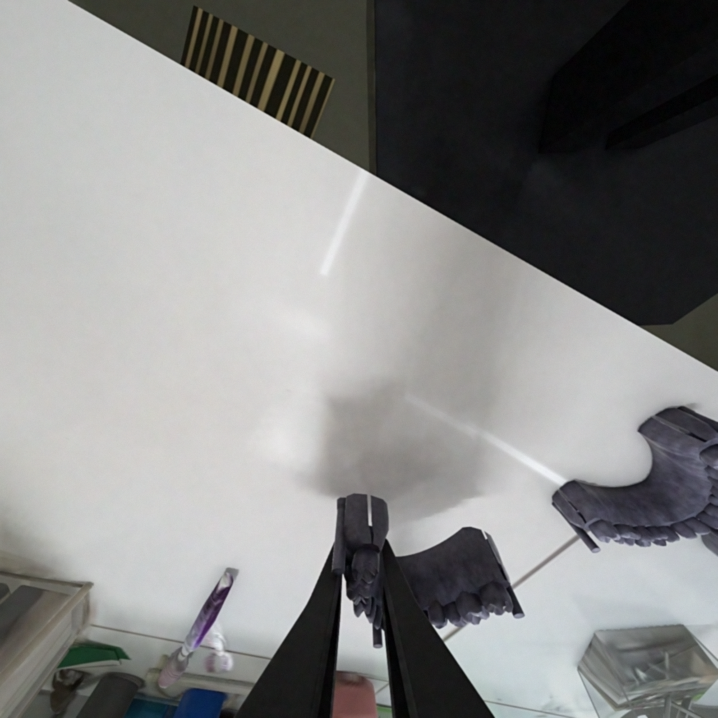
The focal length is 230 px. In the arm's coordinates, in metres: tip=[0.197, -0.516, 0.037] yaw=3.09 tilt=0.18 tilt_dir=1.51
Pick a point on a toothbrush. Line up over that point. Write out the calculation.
Toothbrush: at (174, 673)
Going straight down, the gripper lands at: (360, 483)
Gap right in the image ≈ -0.172 m
Gap up in the image ≈ -0.223 m
Image right, in the arm's axes = (cos(yaw), sin(yaw)) = (cos(3.09), sin(3.09)) = (-0.999, 0.052)
Image up, in the arm's axes = (-sin(yaw), cos(yaw)) = (-0.052, -0.999)
Move = gap right · image right + gap up · image up = -0.172 · (-0.999, 0.052) + (-0.223) · (-0.052, -0.999) = (0.183, 0.214) m
Goal = tip + move = (0.197, -0.516) + (0.183, 0.214) = (0.380, -0.302) m
Distance to move = √(0.183² + 0.214²) = 0.282 m
Lined up to begin with (within 0.02 m)? 0.282 ≥ 0.02, so no
